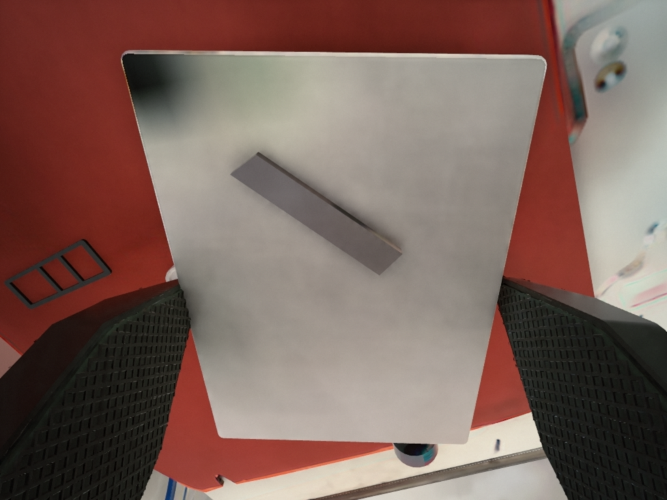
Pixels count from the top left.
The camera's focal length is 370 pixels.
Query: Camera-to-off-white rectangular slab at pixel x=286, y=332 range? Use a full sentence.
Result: The camera is separated from the off-white rectangular slab at pixel x=286, y=332 by 76mm.
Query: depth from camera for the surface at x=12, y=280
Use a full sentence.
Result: Relative to the camera, the surface at x=12, y=280 sits at a depth of 124mm.
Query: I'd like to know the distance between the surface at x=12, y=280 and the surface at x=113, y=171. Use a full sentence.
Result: The 3D distance between the surface at x=12, y=280 and the surface at x=113, y=171 comes to 60mm.
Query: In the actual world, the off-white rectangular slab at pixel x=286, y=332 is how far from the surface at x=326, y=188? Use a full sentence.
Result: The vector from the off-white rectangular slab at pixel x=286, y=332 to the surface at x=326, y=188 has a length of 32mm.
